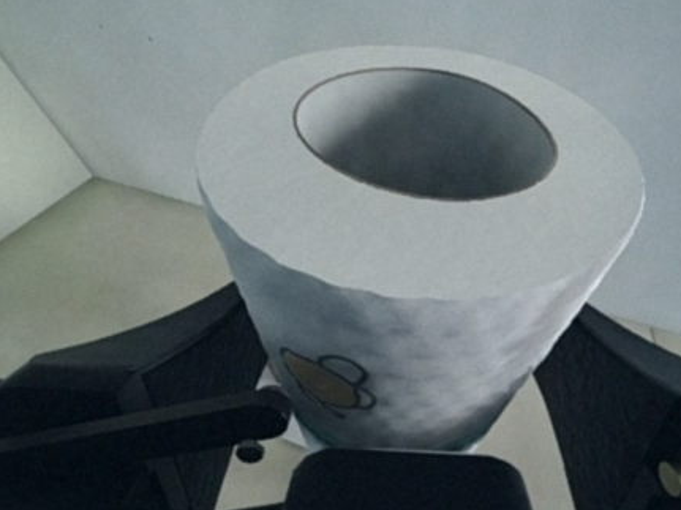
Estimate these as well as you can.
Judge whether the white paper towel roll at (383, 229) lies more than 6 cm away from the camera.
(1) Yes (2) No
(2)

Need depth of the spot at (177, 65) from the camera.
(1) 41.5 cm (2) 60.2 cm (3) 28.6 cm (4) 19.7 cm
(2)

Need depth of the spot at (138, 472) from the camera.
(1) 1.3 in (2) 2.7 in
(2)

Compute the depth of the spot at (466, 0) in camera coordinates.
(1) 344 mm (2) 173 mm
(1)

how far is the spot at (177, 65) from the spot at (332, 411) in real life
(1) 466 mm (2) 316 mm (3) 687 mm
(3)

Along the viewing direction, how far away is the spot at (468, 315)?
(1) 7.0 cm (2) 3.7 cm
(2)

